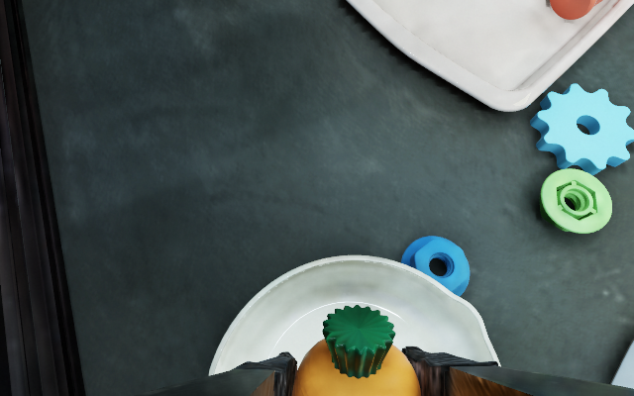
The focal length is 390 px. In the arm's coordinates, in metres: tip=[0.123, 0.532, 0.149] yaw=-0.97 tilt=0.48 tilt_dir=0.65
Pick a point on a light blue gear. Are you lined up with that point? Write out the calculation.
Light blue gear: at (604, 148)
Going straight down, the gripper lands at: (341, 353)
Gap right in the picture ≈ 0.145 m
Gap up in the picture ≈ 0.103 m
Picture right, in the arm's axes = (cos(yaw), sin(yaw)) = (cos(-0.97), sin(-0.97)) = (0.565, -0.825)
Picture up, in the arm's axes = (-sin(yaw), cos(yaw)) = (0.825, 0.565)
Move = gap right · picture right + gap up · picture up = 0.145 · (0.565, -0.825) + 0.103 · (0.825, 0.565) = (0.167, -0.061) m
New position = tip + move = (0.123, 0.532) + (0.167, -0.061) = (0.290, 0.471) m
Distance to move = √(0.167² + (-0.061)²) = 0.178 m
Lined up (within 0.02 m)? 0.178 ≥ 0.02, so no
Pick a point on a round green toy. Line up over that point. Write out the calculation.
Round green toy: at (595, 210)
Going straight down, the gripper lands at: (341, 353)
Gap right in the picture ≈ 0.129 m
Gap up in the picture ≈ 0.067 m
Picture right, in the arm's axes = (cos(yaw), sin(yaw)) = (cos(-0.97), sin(-0.97)) = (0.565, -0.825)
Picture up, in the arm's axes = (-sin(yaw), cos(yaw)) = (0.825, 0.565)
Move = gap right · picture right + gap up · picture up = 0.129 · (0.565, -0.825) + 0.067 · (0.825, 0.565) = (0.128, -0.069) m
New position = tip + move = (0.123, 0.532) + (0.128, -0.069) = (0.251, 0.463) m
Distance to move = √(0.128² + (-0.069)²) = 0.145 m
Lined up before the move (within 0.02 m)? 0.145 ≥ 0.02, so no
